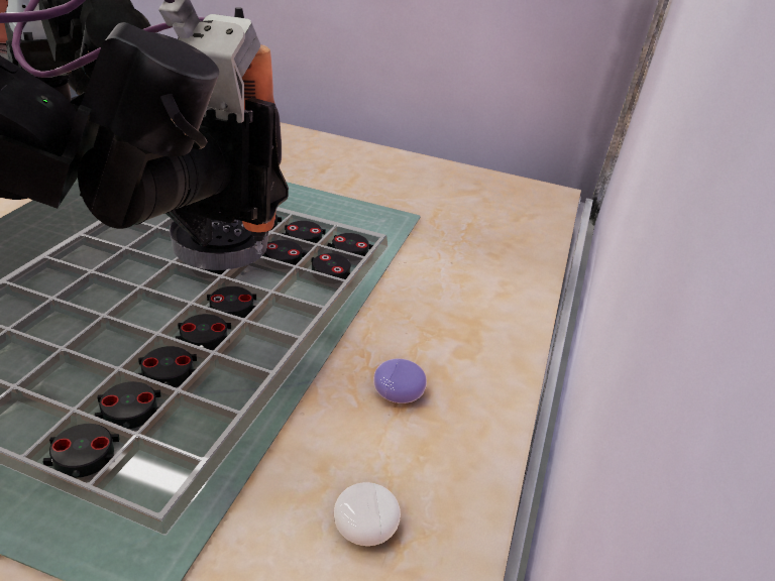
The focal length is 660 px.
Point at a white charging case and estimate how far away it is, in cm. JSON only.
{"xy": [363, 526], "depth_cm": 48.0}
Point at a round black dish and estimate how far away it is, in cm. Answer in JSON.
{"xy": [203, 259], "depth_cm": 71.7}
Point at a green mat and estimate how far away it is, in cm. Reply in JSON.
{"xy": [133, 549], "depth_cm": 46.7}
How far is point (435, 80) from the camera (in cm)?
109.2
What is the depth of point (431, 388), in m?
0.635
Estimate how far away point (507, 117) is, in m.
1.086
